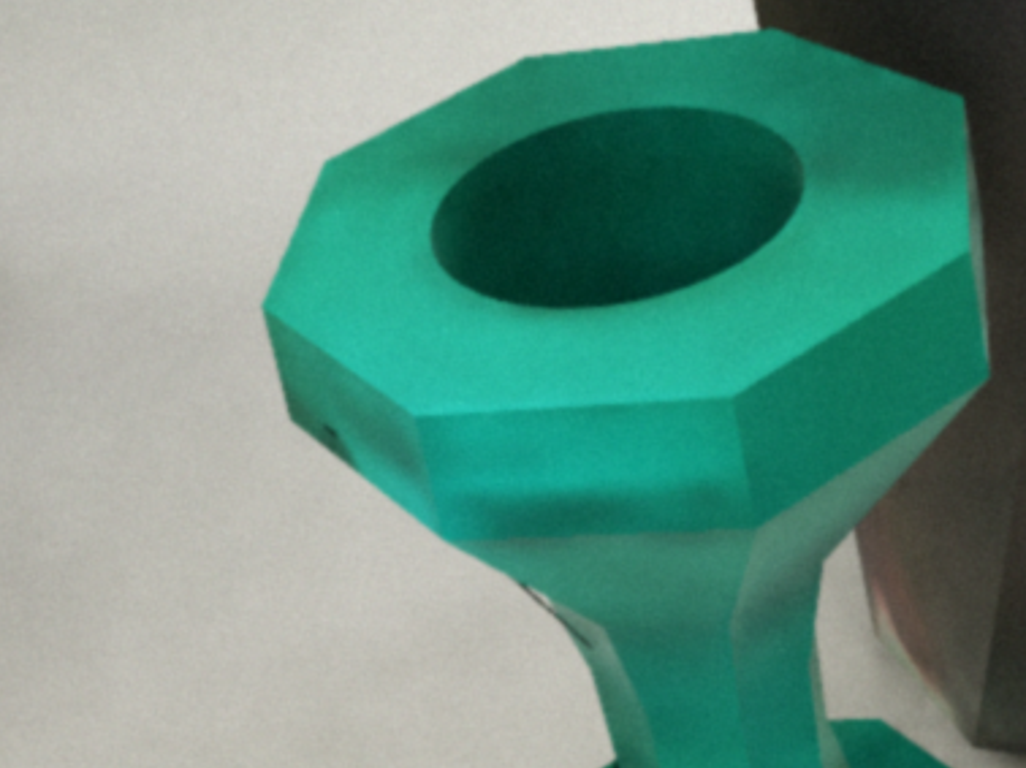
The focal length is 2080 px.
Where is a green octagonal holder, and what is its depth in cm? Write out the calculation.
Pixel: (555, 378)
Endpoints: (285, 402), (966, 402)
Apparent size = 966 - 285 = 681 px
Real size ≈ 11.9 cm
Depth = focal length × real size / apparent size = 2080 × 11.9 / 681 = 36.3 cm
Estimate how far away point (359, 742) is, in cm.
58.1
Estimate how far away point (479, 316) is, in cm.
35.7
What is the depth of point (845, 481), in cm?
34.7
